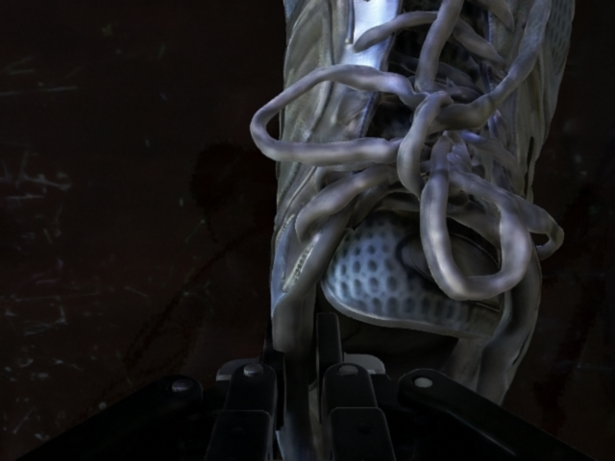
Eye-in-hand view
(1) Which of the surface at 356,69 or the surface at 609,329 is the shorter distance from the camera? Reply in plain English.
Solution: Weighing the surface at 356,69 against the surface at 609,329 for camera distance, the nearer is the surface at 356,69.
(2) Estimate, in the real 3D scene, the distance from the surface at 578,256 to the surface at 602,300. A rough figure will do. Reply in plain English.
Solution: The straight-line distance between the surface at 578,256 and the surface at 602,300 is 4 cm.
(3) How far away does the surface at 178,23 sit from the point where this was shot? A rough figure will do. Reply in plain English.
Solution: Seen from the camera, the surface at 178,23 lies at a depth of 30 cm.
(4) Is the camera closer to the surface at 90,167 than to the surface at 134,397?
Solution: No.
